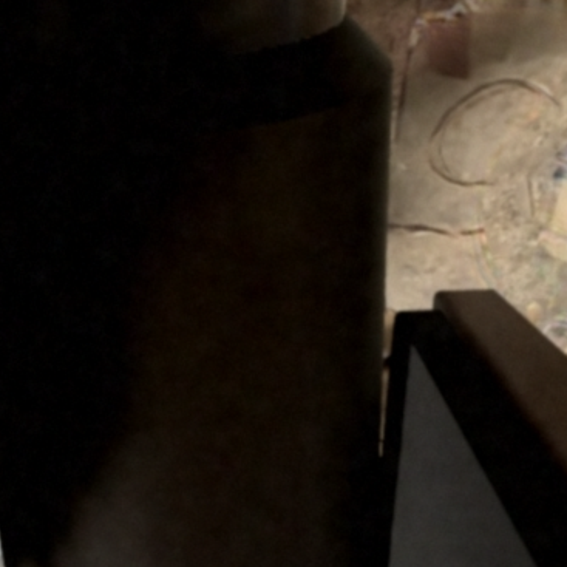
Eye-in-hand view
> the depth at the long dark handled chisel at column 220, row 167?
Options: 70mm | 38mm
38mm
> the depth at point column 291, row 390?
Options: 22mm | 44mm
44mm
> the depth at point column 62, row 254?
Options: 61mm | 39mm | 97mm | 153mm
39mm
